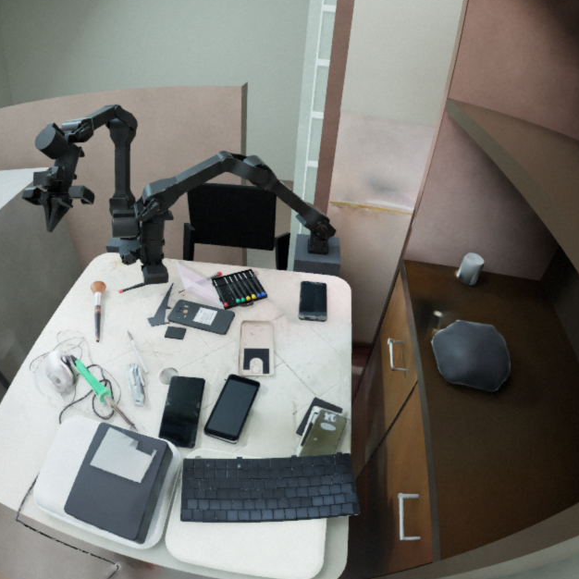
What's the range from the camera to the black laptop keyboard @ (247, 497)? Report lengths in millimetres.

539 millimeters.

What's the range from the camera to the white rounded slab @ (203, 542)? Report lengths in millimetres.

478 millimeters.

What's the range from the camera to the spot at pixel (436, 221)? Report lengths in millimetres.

725 millimeters.

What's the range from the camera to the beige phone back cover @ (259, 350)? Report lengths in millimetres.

830 millimeters.

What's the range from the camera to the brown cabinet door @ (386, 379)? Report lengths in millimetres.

817 millimeters.

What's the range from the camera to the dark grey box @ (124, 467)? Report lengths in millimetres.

516 millimeters.

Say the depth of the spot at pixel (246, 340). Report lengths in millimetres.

848 millimeters.

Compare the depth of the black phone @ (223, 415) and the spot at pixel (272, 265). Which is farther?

The spot at pixel (272, 265).

